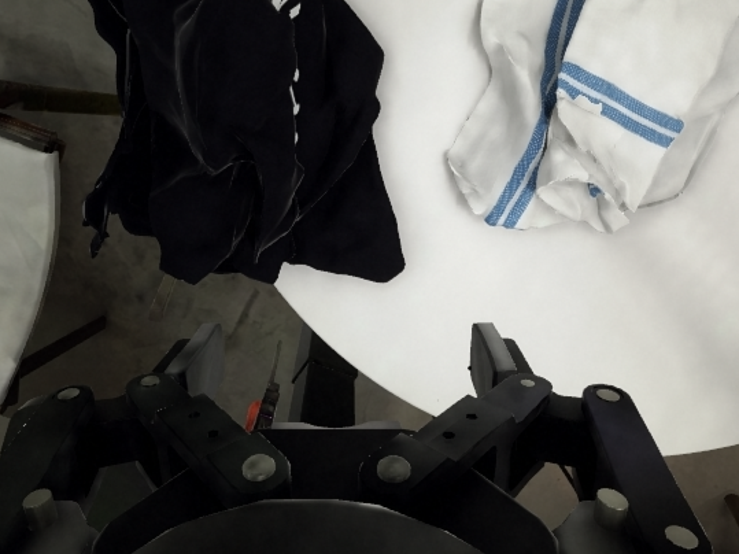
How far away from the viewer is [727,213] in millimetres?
541

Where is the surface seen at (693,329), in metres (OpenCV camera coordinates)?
(0.327, 0.053, 0.579)

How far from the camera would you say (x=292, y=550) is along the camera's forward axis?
66mm

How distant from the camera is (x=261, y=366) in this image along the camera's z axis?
4.456 feet

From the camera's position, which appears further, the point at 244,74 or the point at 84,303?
the point at 84,303

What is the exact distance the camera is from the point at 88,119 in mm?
1175

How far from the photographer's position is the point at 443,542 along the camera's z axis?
7.3cm

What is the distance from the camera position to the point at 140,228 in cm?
51.3

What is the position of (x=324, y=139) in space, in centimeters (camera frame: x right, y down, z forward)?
(-3.8, -11.7, 48.9)

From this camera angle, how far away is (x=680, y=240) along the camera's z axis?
54.9 cm

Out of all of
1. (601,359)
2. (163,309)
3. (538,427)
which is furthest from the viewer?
(163,309)

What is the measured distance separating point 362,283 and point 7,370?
645 mm

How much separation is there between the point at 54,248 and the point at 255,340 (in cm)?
56.6

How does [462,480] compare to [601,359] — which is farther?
[601,359]

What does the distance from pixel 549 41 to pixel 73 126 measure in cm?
103.3

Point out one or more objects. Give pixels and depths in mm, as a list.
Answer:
- white chair [14,232]: 820 mm
- black garment [283,166]: 426 mm
- white towel [594,148]: 469 mm

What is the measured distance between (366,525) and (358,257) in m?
0.439

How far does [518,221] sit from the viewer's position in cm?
49.4
